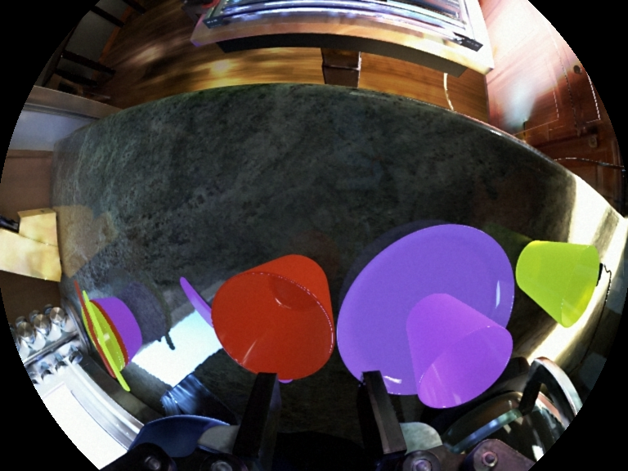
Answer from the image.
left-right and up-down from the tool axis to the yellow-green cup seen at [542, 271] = right by 203 mm and up by 22 mm
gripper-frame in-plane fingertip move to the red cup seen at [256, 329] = left by 47 mm and down by 25 mm
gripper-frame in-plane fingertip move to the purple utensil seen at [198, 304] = left by 134 mm and down by 39 mm
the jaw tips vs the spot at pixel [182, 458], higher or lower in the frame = higher
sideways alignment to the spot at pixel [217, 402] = left by 151 mm
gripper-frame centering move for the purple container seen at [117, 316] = left by 285 mm and down by 75 mm
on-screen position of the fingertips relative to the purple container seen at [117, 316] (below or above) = below
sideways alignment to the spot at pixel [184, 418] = left by 215 mm
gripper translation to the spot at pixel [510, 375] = right by 254 mm, down by 133 mm and forward by 68 mm
